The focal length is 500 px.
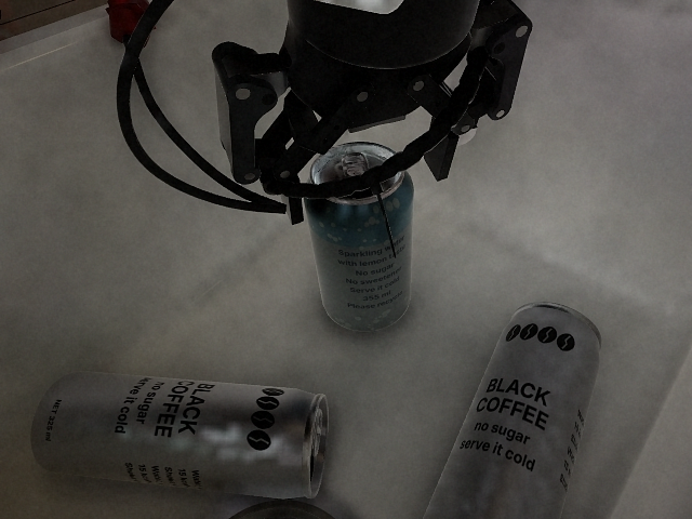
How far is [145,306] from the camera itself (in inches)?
14.30

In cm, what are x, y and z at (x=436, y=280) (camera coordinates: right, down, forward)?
(7.0, 1.6, 38.4)

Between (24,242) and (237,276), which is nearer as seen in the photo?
(24,242)

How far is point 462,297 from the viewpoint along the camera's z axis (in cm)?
37.1

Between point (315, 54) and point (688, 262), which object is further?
point (688, 262)

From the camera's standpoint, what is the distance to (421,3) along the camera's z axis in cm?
16.0

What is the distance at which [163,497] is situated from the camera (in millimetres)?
289

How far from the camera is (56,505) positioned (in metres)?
0.290

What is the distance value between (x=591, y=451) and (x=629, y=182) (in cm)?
16.8

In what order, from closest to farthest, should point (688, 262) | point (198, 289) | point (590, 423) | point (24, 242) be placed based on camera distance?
point (24, 242) → point (590, 423) → point (688, 262) → point (198, 289)

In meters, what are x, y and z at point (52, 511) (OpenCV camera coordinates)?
(-0.169, 0.146, 0.288)

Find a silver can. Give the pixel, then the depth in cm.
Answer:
[531, 436], 23.9 cm

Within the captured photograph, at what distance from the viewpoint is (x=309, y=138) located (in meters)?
0.225

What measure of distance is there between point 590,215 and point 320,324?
0.206 metres

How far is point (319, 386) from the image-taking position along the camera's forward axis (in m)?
0.333

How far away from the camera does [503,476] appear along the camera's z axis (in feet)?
0.744

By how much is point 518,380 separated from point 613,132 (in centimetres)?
16.7

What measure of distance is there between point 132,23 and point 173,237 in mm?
144
